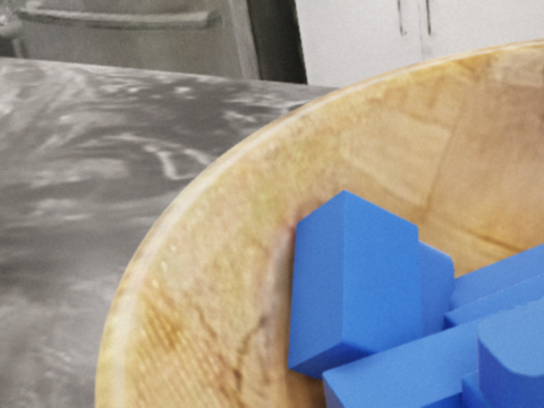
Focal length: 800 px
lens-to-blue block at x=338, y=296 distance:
0.28 m.
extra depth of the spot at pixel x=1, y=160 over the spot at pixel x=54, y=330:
0.20 m.
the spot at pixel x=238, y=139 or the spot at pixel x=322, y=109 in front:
The spot at pixel x=322, y=109.
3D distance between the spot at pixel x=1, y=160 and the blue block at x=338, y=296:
0.40 m.
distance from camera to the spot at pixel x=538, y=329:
0.22 m.
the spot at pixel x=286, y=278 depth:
0.31 m.
